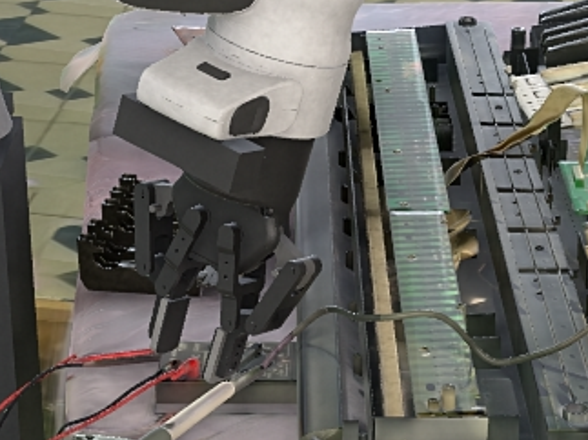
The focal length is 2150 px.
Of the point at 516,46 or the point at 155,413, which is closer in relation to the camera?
the point at 155,413

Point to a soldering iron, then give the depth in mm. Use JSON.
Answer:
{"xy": [213, 399], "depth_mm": 1385}

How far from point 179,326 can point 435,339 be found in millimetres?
168

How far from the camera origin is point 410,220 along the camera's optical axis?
1.601 metres

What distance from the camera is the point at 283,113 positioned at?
4.144ft

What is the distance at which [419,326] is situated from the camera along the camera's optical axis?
4.662 feet

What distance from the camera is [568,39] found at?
2.045 m

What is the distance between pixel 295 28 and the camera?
1.254 m

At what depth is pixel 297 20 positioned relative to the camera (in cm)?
125.3

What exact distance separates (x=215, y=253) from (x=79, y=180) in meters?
1.808

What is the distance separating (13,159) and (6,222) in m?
0.072

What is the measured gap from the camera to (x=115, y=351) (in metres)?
1.512

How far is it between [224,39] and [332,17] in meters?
0.065

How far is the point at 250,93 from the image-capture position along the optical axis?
124.0cm

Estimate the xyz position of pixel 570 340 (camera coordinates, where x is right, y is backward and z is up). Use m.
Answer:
(0.175, -1.349, -0.076)

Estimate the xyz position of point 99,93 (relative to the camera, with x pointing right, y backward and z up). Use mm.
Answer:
(-185, -2062, 120)
